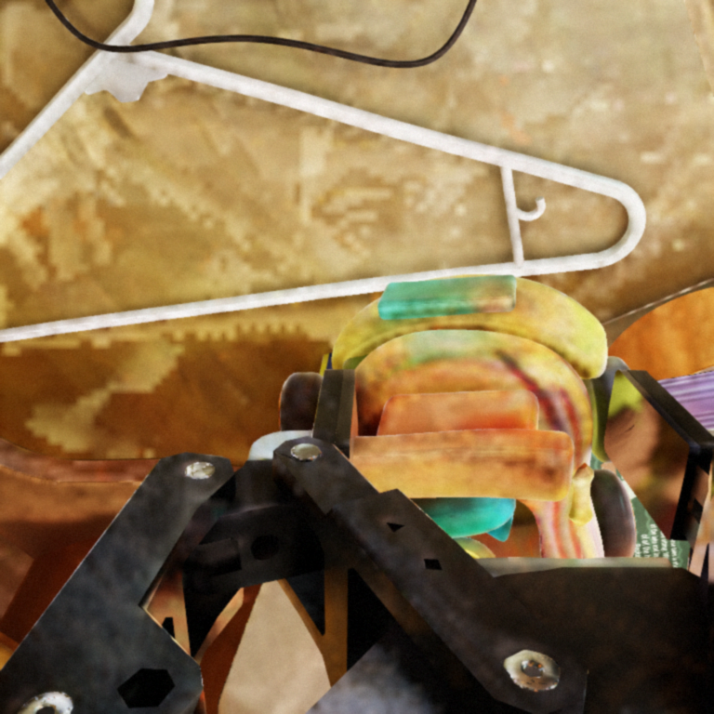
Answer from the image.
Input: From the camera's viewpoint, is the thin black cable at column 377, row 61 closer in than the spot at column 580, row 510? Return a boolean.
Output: false
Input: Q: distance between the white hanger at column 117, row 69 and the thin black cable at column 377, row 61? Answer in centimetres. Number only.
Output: 11.3
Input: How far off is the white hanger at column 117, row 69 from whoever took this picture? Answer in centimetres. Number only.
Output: 29.3
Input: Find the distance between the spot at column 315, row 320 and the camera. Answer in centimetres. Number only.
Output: 37.1
